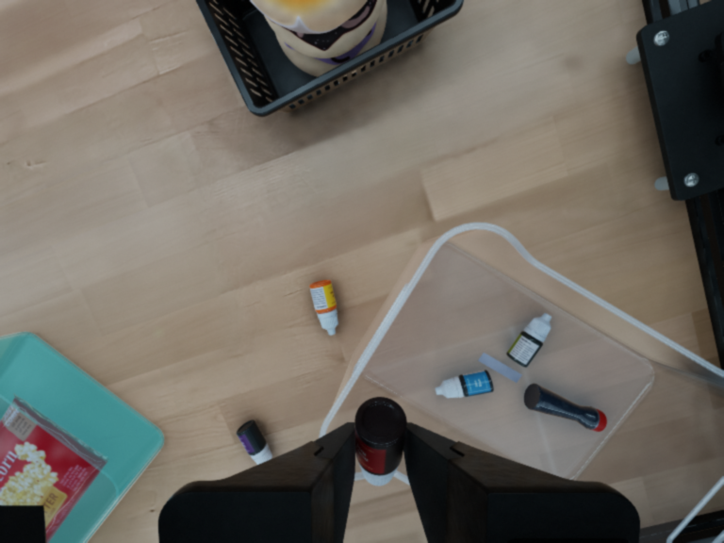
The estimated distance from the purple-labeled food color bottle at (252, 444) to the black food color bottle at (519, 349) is 24.9 centimeters.
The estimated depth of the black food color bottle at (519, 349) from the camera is 27.0 centimeters.
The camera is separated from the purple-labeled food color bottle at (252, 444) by 29.8 centimeters.
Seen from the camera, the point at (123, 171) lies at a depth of 28.6 centimeters.
